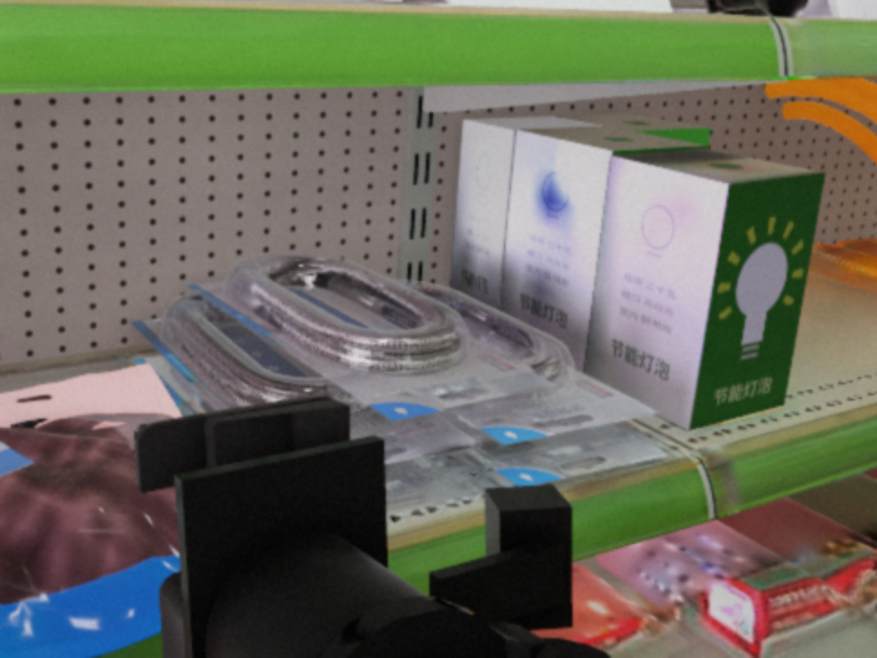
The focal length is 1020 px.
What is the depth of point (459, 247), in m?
0.938
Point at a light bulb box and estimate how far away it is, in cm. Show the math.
Pixel: (709, 278)
Endpoints: (672, 421), (720, 152)
Span in pixels = √((720 − 672)² + (421 − 152)²) = 273 px
Physical span ≈ 20.1 cm
Distance = focal length × physical span / span in pixels = 1020 × 20.1 / 273 = 75.1 cm
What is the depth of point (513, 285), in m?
0.874
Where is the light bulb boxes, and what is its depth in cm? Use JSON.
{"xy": [549, 222], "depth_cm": 82.4}
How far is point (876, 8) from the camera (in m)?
0.730
